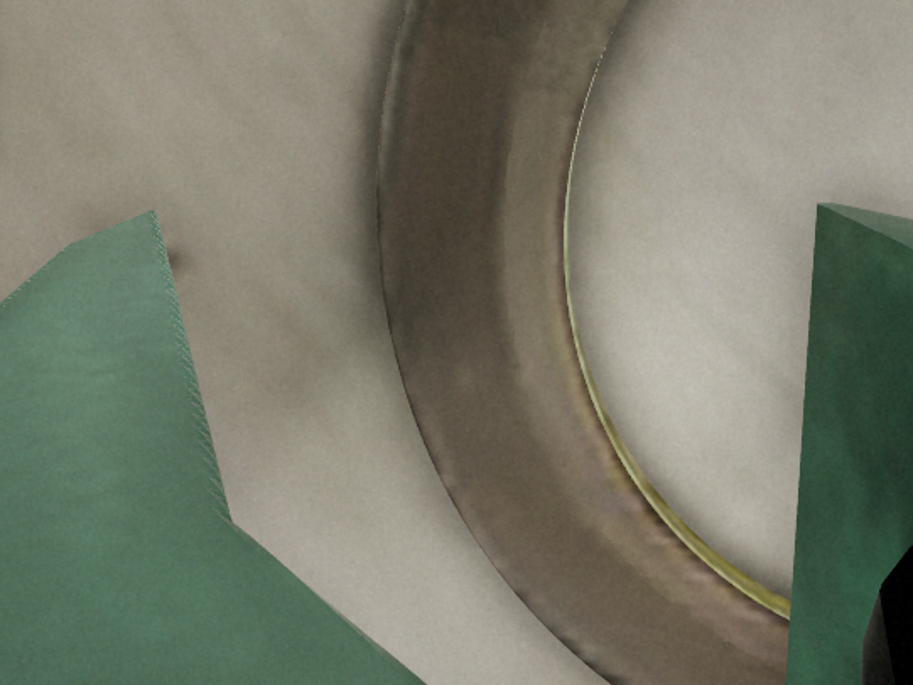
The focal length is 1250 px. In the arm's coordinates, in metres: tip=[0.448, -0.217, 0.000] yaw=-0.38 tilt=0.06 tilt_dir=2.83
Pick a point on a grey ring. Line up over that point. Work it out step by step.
Grey ring: at (689, 652)
Spot straight below the gripper: (553, 406)
Error right in the picture ≈ 0.011 m
Error up in the picture ≈ -0.022 m
Picture right, in the arm's axes = (cos(yaw), sin(yaw)) = (cos(-0.38), sin(-0.38)) = (0.929, -0.371)
Picture up, in the arm's axes = (-sin(yaw), cos(yaw)) = (0.371, 0.929)
Move = error right × picture right + error up × picture up = 0.011 × (0.929, -0.371) + (-0.022) × (0.371, 0.929) = (0.002, -0.025) m
Target = tip + move = (0.448, -0.217) + (0.002, -0.025) = (0.450, -0.242) m
Length of the move = √(0.002² + (-0.025)²) = 0.025 m
Lined up already (within 0.02 m)? 0.025 ≥ 0.02, so no
